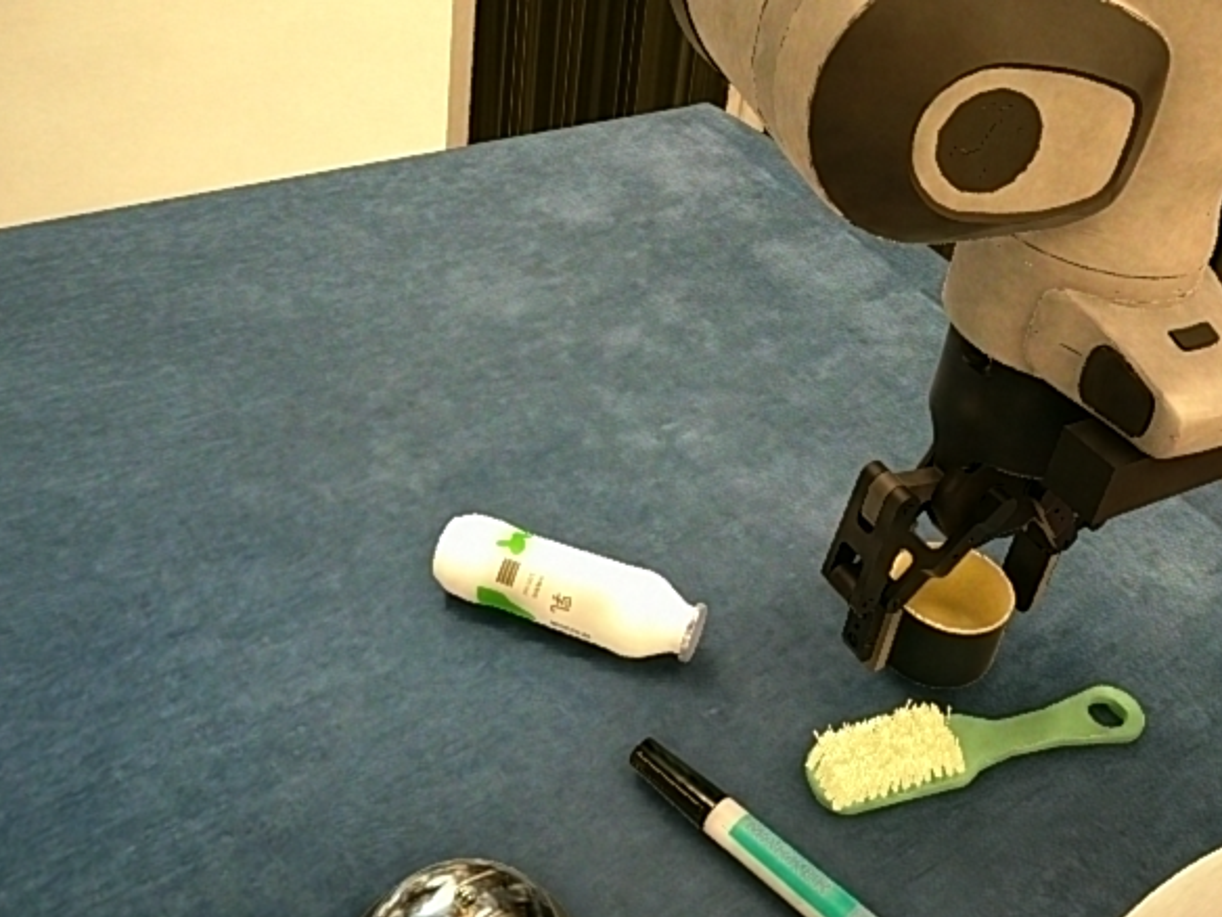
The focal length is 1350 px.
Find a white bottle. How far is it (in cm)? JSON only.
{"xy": [572, 599], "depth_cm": 57.7}
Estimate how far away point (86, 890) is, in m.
0.47
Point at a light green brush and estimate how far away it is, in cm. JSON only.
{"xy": [953, 746], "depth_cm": 56.2}
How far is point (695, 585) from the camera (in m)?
0.64
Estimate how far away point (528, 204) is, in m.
0.88
